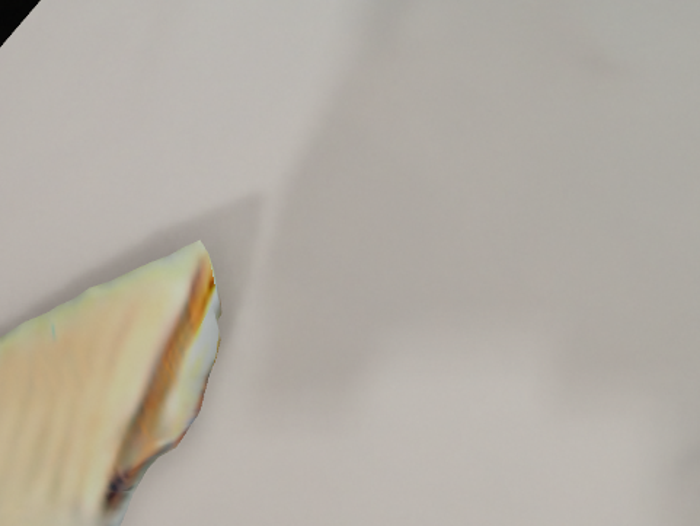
Query: Distance of the spot at pixel x=67, y=461 from the lens? Measure in meters. Return JSON.
Result: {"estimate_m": 0.181}
Query: please estimate depth for the spot at pixel x=45, y=456
Measure in meters. Return JSON.
Result: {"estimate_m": 0.181}
Query: Next, the distance between the spot at pixel x=45, y=456 and the spot at pixel x=136, y=280. Measure in meters. Return JSON.
Result: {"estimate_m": 0.033}
Query: How far back from the lens is the spot at pixel x=136, y=280? Measure in meters. Return JSON.
Result: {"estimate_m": 0.186}
